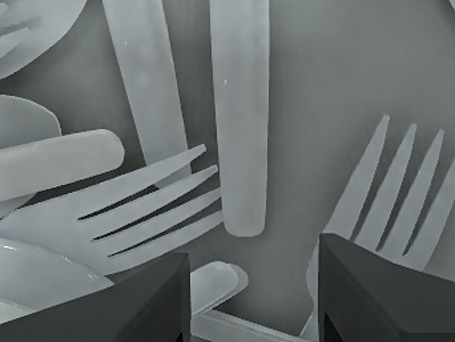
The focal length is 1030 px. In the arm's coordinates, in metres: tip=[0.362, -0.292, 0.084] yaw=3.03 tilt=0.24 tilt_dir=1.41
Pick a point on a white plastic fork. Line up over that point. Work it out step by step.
White plastic fork: at (53, 217)
Going straight down, the gripper lands at: (258, 102)
Gap right in the image ≈ -0.044 m
Gap up in the image ≈ -0.029 m
Image right, in the arm's axes = (cos(yaw), sin(yaw)) = (cos(3.03), sin(3.03)) = (-0.994, 0.111)
Image up, in the arm's axes = (-sin(yaw), cos(yaw)) = (-0.111, -0.994)
Move = gap right × image right + gap up × image up = -0.044 × (-0.994, 0.111) + (-0.029) × (-0.111, -0.994) = (0.047, 0.024) m
New position = tip + move = (0.362, -0.292) + (0.047, 0.024) = (0.409, -0.268) m
Distance to move = √(0.047² + 0.024²) = 0.053 m
Already lined up (within 0.02 m)? 0.053 ≥ 0.02, so no
